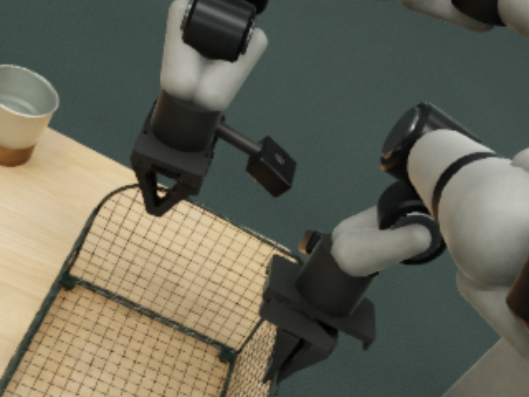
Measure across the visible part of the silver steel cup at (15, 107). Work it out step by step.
Actual size ≈ 10.8 cm
Endpoints: (1, 165), (26, 69)
Size in pixels = √((26 − 1)² + (165 − 69)²) = 99 px
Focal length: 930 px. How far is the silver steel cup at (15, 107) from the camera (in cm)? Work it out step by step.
Distance from the camera = focal length × actual size / size in pixels = 930 × 10.8 / 99 = 101.5 cm
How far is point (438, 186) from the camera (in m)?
0.581
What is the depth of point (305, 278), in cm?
77.4
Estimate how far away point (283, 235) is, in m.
2.158
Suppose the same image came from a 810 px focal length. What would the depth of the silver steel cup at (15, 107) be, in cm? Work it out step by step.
Distance from the camera = focal length × actual size / size in pixels = 810 × 10.8 / 99 = 88.4 cm
